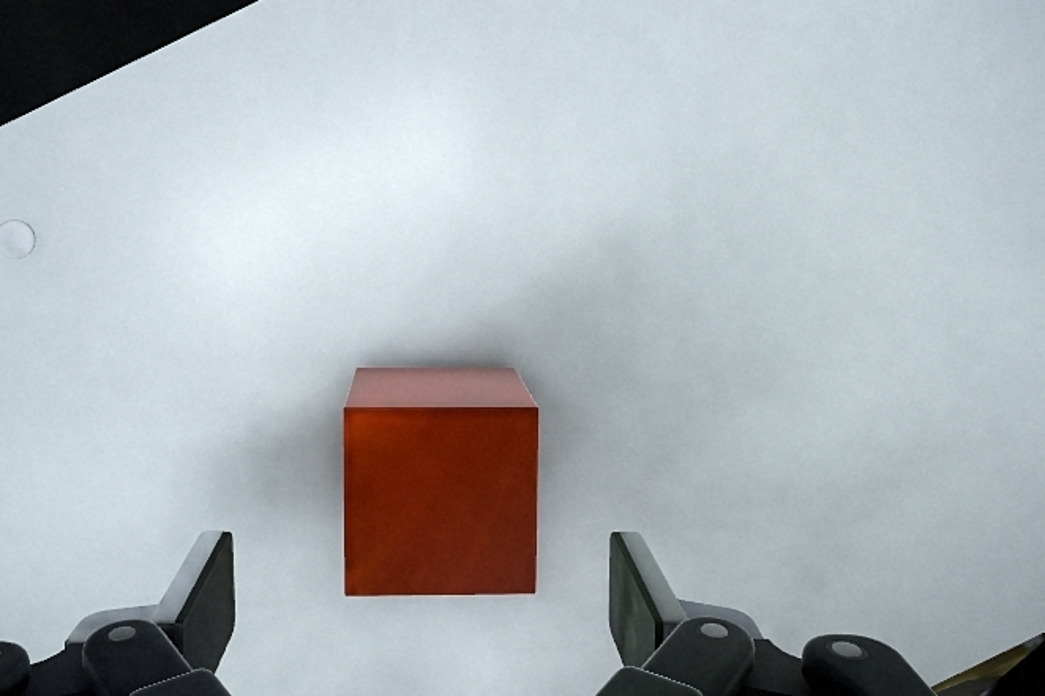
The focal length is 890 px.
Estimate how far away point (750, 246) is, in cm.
28.1
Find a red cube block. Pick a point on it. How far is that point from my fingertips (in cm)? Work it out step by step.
Where the fingertips would meet: at (423, 560), depth: about 19.3 cm
Red cube block: at (449, 513), depth: about 23.2 cm
Ahead = object depth - fingertip depth = 23.2 - 19.3 = 3.9 cm
Right of the fingertips: about 0.6 cm
Down from the fingertips: about 0.0 cm
Straight-line distance = sqrt(ahead^2 + right^2 + down^2) = sqrt(3.9^2 + 0.6^2 + 0.0^2) = 3.9 cm
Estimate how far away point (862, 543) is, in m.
0.292
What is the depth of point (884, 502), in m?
0.291
